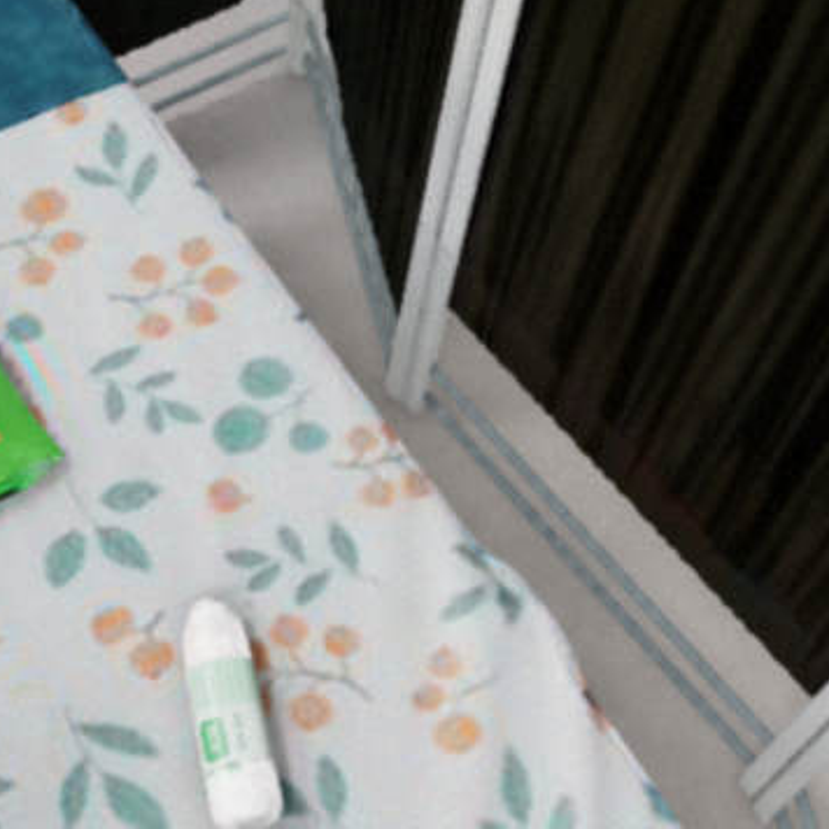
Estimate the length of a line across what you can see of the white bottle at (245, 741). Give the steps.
Physical span ≈ 3.7 cm
Edge pixels: (200, 751), (270, 737)
Span in the image = √((270 - 200)² + (751 - 737)²) = 71 px
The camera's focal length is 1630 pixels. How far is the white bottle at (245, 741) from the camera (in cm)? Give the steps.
Depth = focal length × physical span / span in the image = 1630 × 3.7 / 71 = 84.9 cm
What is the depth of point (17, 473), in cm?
94.0
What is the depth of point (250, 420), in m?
0.985
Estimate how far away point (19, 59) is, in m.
1.136
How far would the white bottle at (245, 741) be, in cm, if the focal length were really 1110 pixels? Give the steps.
Depth = focal length × physical span / span in the image = 1110 × 3.7 / 71 = 57.8 cm
